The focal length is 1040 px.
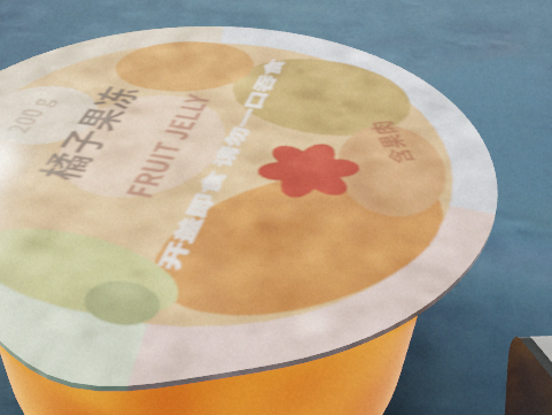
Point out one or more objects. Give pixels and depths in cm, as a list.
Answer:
- orange cup [181,336]: 12.8 cm

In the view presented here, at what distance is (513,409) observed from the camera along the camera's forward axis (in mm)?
146

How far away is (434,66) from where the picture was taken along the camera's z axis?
0.989ft

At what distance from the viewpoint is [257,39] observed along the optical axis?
19.2cm

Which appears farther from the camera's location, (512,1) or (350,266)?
(512,1)

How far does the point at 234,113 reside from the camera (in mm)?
171

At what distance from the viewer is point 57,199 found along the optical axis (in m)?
0.15

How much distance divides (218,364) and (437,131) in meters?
0.06

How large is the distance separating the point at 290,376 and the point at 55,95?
0.218 feet

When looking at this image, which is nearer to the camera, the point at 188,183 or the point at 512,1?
the point at 188,183

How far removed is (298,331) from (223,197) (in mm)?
30

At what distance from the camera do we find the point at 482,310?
8.55 inches

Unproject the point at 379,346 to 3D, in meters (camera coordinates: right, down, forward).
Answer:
(0.015, 0.020, 0.149)

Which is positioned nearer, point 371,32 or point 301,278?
point 301,278

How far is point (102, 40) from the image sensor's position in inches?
7.50

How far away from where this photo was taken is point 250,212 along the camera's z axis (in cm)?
14.9

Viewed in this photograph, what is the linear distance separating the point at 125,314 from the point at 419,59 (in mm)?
192

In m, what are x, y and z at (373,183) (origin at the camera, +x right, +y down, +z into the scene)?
(0.014, -0.004, 0.156)
